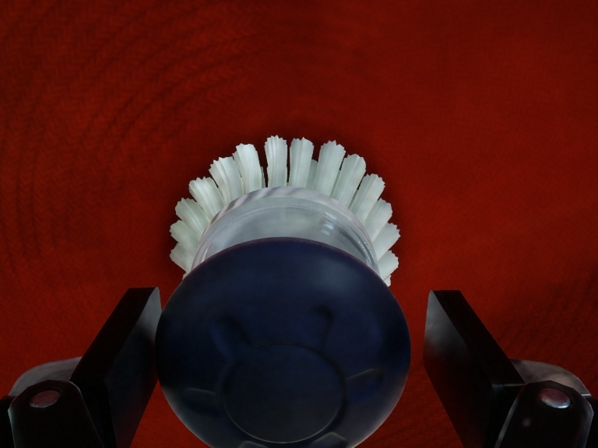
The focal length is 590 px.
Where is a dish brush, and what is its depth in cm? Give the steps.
Pixel: (311, 358)
Edge pixels: (173, 291), (391, 291)
Size in the image = 391 - 173 = 218 px
True size: about 4.7 cm
Distance from the camera = focal length * true size / size in the image = 590 * 4.7 / 218 = 12.7 cm
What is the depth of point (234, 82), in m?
0.178
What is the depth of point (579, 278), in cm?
20.4
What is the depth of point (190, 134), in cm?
18.4
